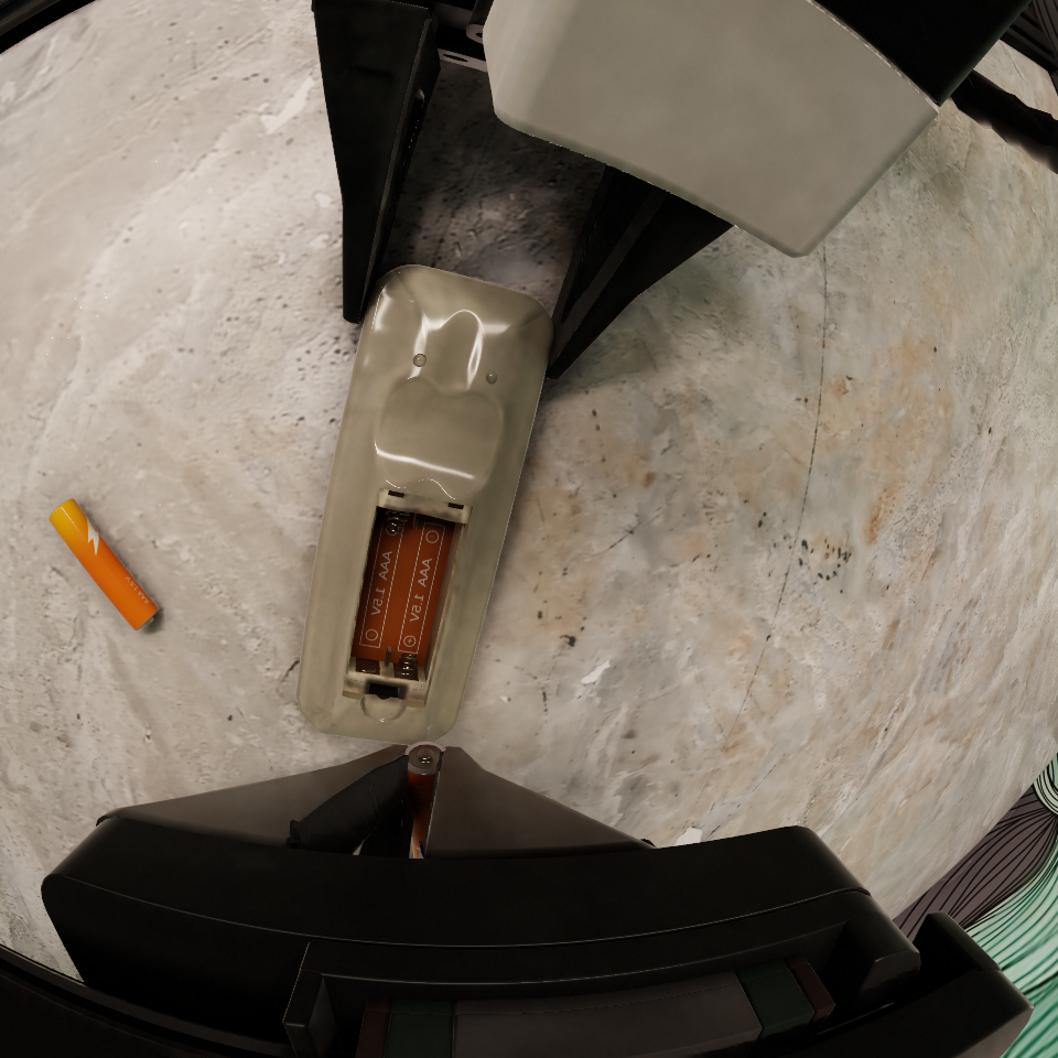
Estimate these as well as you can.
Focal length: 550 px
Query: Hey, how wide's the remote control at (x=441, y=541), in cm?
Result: about 4.7 cm
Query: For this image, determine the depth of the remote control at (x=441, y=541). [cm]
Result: about 15.0 cm
